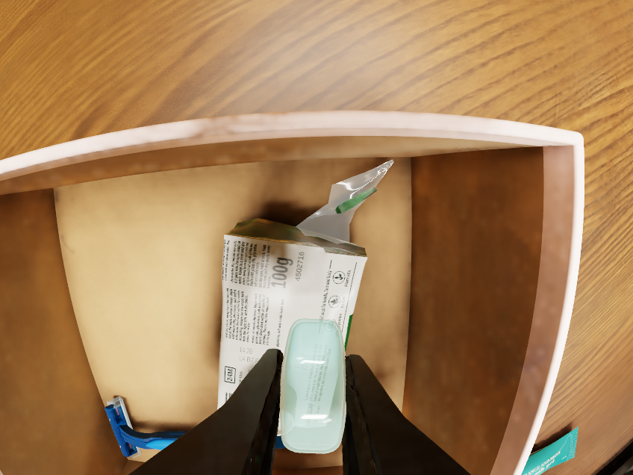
- Measure the blue razor at pixel (125, 440) to the toothbrush cover at pixel (314, 417), straight line. I need it in mm.
= 161
- Say whether the blue razor at pixel (125, 440) is located less than 270 mm from the camera that shot this. Return a boolean.
= True
- Assess if the point at (91, 264) is at a larger distance from the camera than the toothbrush cover at pixel (314, 417). Return a boolean.
= True
